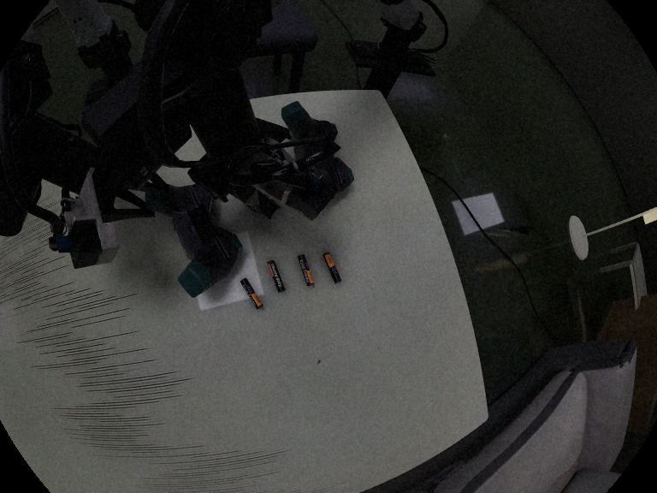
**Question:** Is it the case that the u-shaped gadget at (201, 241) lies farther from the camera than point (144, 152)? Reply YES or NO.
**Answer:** YES.

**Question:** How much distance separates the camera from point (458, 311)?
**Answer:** 375 millimeters.

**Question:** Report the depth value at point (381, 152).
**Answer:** 417 millimeters.

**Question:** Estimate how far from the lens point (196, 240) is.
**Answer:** 285 millimeters.

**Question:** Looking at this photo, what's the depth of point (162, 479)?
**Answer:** 215 millimeters.

